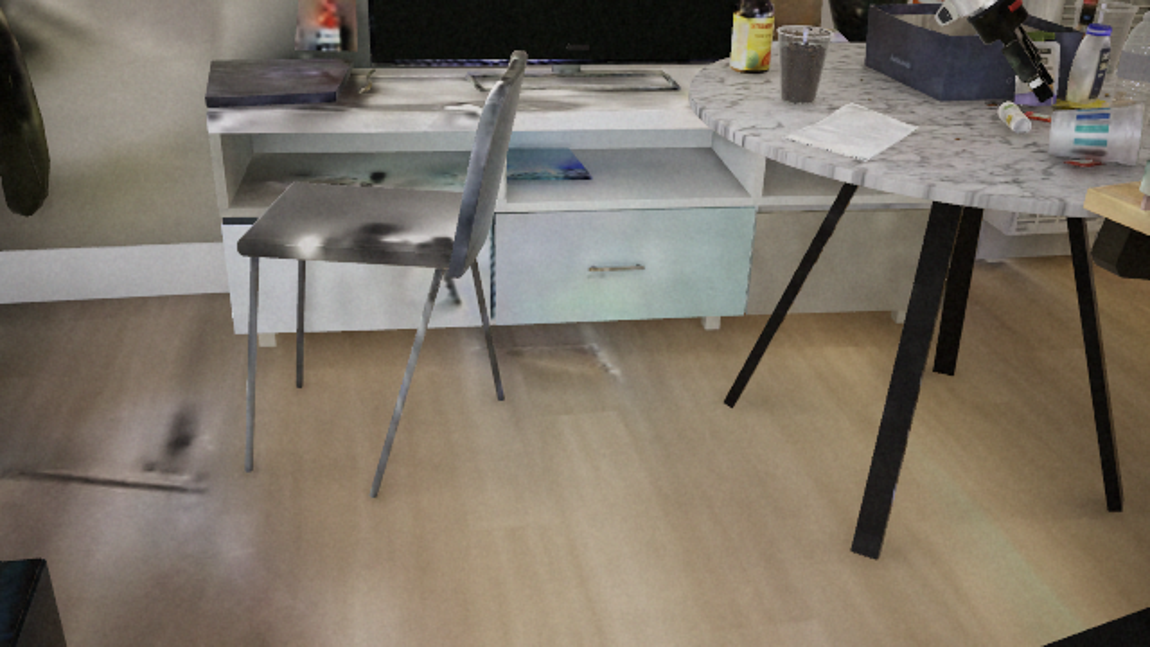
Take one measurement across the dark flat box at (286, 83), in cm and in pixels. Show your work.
True size ~ 29.7 cm
Edge pixels: (207, 83), (346, 83)
Size in pixels = 346 - 207 = 139 px
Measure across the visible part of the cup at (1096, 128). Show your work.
True size ~ 7.7 cm
Edge pixels: (1092, 159), (1099, 107)
Size in pixels = sqrt((1099 - 1092)**2 + (159 - 107)**2) = 52 px
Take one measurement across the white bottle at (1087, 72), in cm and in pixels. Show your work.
True size ~ 12.0 cm
Edge pixels: (1080, 104), (1097, 36)
Size in pixels = sqrt((1097 - 1080)**2 + (104 - 36)**2) = 70 px
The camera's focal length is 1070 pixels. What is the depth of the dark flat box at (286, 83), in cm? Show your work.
Depth = focal length * true size / size in pixels = 1070 * 29.7 / 139 = 228.6 cm
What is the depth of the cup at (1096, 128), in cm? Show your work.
Depth = focal length * true size / size in pixels = 1070 * 7.7 / 52 = 158.4 cm
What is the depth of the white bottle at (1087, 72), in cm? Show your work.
Depth = focal length * true size / size in pixels = 1070 * 12.0 / 70 = 183.4 cm
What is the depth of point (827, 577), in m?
1.895
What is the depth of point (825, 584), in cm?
187.7
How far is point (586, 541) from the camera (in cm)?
196.3
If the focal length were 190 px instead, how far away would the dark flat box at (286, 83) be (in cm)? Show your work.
Depth = focal length * true size / size in pixels = 190 * 29.7 / 139 = 40.6 cm
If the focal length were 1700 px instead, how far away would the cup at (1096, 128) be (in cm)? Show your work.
Depth = focal length * true size / size in pixels = 1700 * 7.7 / 52 = 251.7 cm
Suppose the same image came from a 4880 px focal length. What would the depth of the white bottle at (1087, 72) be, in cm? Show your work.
Depth = focal length * true size / size in pixels = 4880 * 12.0 / 70 = 836.6 cm
